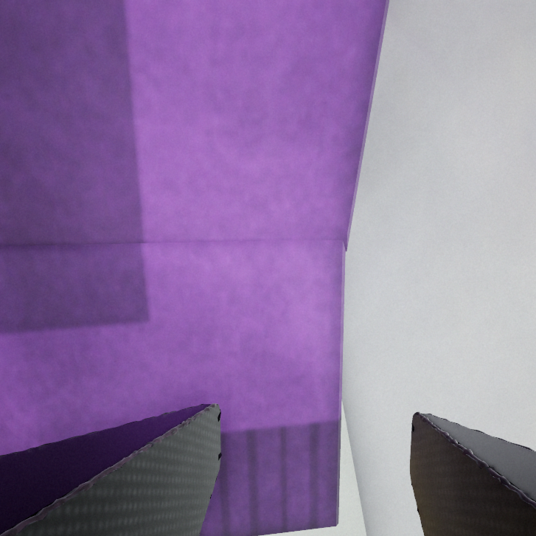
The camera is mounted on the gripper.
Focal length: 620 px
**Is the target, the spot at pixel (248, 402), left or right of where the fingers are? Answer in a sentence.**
The spot at pixel (248, 402) lies to the gripper's left.

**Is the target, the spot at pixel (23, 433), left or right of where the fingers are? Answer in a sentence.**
The spot at pixel (23, 433) lies to the gripper's left.

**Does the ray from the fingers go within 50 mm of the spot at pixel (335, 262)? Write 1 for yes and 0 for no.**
1

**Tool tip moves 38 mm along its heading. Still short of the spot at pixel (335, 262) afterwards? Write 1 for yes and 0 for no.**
0

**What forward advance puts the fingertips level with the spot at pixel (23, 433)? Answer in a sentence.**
Counting only the direction the gripper points, the spot at pixel (23, 433) is ahead of the jaw tips by 8 mm.

